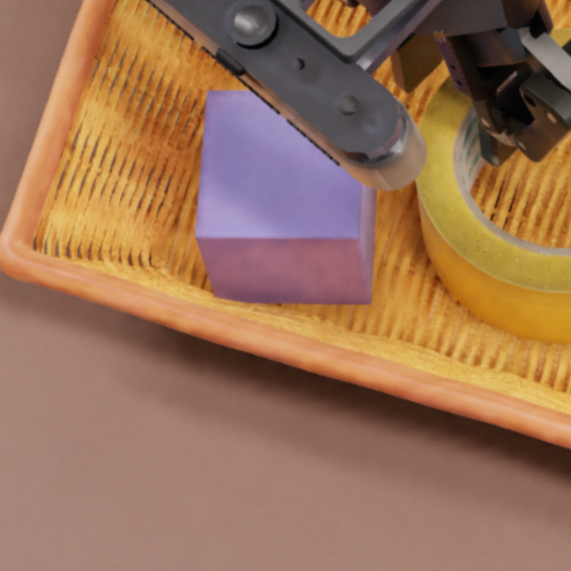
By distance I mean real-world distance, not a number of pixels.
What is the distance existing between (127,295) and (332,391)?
10.1 centimetres

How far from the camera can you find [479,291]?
3.150 ft

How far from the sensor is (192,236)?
1.011 meters

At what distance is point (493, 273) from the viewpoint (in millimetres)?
940

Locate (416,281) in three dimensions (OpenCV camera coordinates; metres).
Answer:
(0.050, -0.001, 0.994)

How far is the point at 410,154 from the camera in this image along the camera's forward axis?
0.805 metres

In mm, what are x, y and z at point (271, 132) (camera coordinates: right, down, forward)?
(-5, -57, 958)

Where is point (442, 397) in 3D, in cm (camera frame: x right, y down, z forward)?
(5.5, 3.9, 90.7)

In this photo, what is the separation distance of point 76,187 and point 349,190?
0.346 feet

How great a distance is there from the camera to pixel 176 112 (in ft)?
3.330

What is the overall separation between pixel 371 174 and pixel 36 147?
0.193 m

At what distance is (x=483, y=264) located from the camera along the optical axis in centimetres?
94.1

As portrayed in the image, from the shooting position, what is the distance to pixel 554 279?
3.071 feet

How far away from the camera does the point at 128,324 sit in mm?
1010

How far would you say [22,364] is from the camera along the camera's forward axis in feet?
3.306
